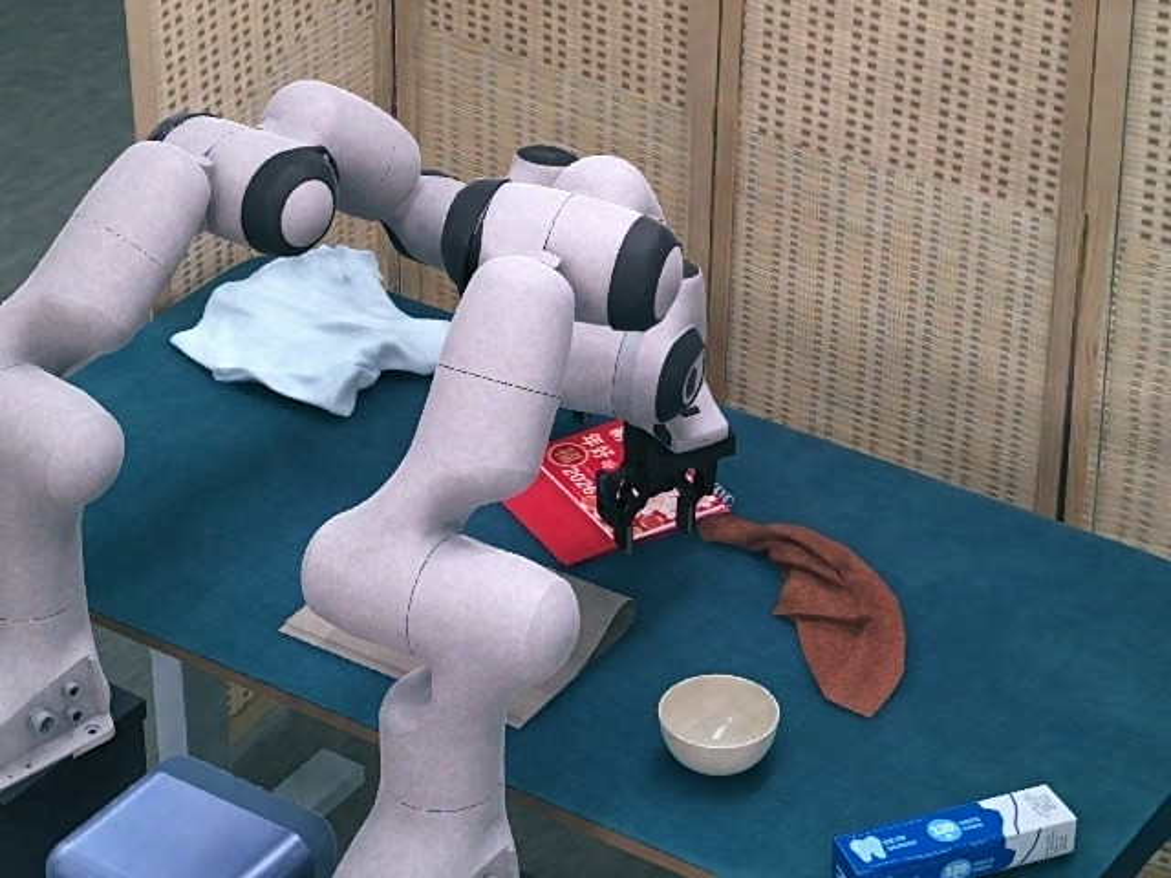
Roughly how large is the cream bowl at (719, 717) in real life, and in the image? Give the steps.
Real size ≈ 11.9 cm
Edges: (660, 725), (777, 725)
Apparent size = 777 − 660 = 117 px
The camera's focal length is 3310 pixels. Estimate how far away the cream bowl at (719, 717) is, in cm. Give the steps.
Depth = focal length × real size ÷ apparent size = 3310 × 11.9 ÷ 117 = 336.7 cm
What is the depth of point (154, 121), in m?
3.837
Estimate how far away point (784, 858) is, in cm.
310.8
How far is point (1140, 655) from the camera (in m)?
3.383
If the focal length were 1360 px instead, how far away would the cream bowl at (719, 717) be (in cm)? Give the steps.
Depth = focal length × real size ÷ apparent size = 1360 × 11.9 ÷ 117 = 138.3 cm
